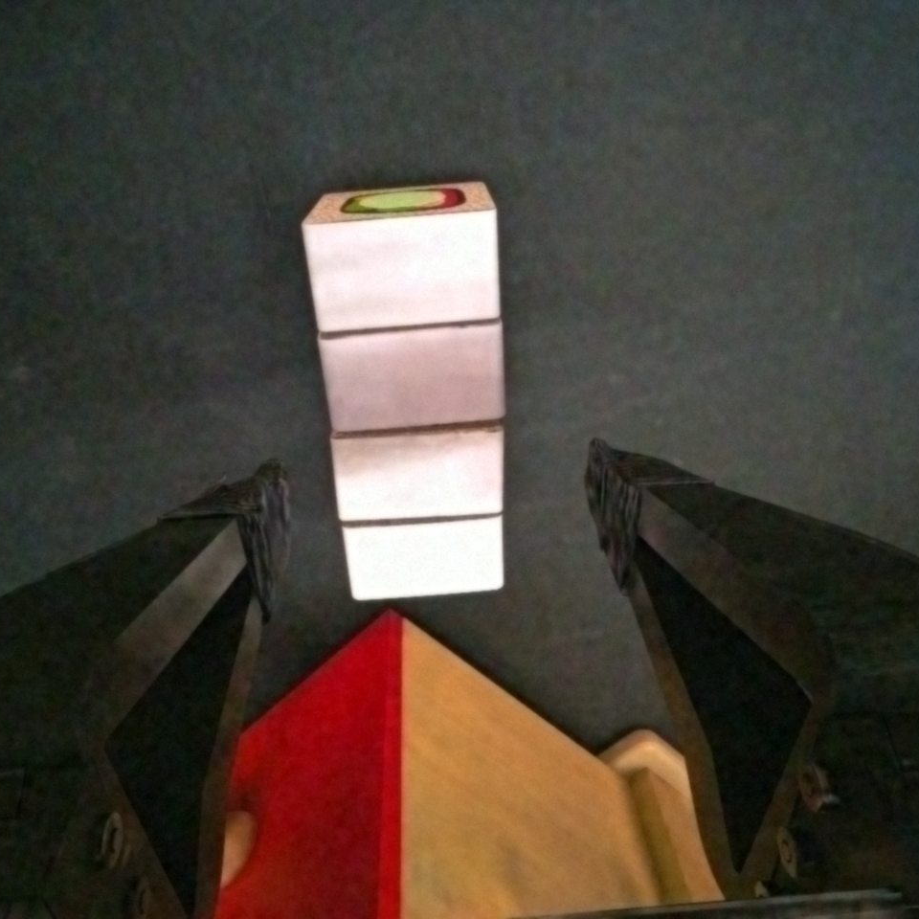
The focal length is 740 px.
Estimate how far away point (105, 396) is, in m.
0.19
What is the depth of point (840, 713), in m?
0.07
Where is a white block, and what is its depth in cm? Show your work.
Location: (439, 232)
Edges: (307, 264), (497, 249)
Apparent size = √((497 − 307)² + (264 − 249)²) = 191 px
True size ≈ 3.6 cm
Depth = focal length × true size ÷ apparent size = 740 × 3.6 ÷ 191 = 13.9 cm
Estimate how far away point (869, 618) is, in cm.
7.3
